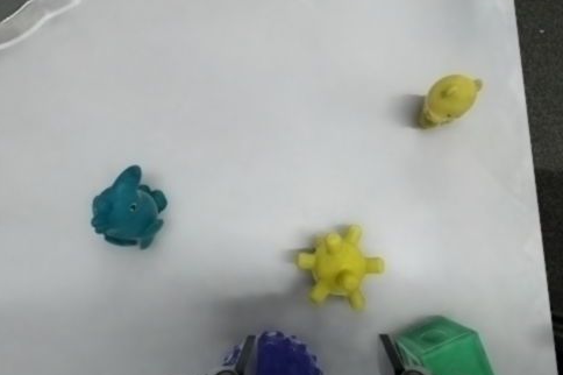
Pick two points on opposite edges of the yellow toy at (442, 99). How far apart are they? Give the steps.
Real size ≈ 3.9 cm
Edge pixels: (428, 91), (466, 112)
Size in pixels = √((466 − 428)² + (112 − 91)²) = 43 px
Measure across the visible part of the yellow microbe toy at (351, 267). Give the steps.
Real size ≈ 5.8 cm
Edge pixels: (316, 281), (380, 257)
Size in pixels = √((380 − 316)² + (281 − 257)²) = 68 px
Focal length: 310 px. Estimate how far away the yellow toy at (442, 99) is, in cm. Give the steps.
Depth = focal length × real size / size in pixels = 310 × 3.9 / 43 = 28.1 cm
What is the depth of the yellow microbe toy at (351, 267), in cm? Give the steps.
Depth = focal length × real size / size in pixels = 310 × 5.8 / 68 = 26.4 cm
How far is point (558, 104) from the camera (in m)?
1.13
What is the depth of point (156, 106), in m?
0.32
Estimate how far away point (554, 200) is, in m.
1.05
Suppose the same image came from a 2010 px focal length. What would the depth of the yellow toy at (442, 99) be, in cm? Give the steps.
Depth = focal length × real size / size in pixels = 2010 × 3.9 / 43 = 182.3 cm
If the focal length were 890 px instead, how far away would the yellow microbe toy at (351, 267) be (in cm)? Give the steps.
Depth = focal length × real size / size in pixels = 890 × 5.8 / 68 = 75.9 cm
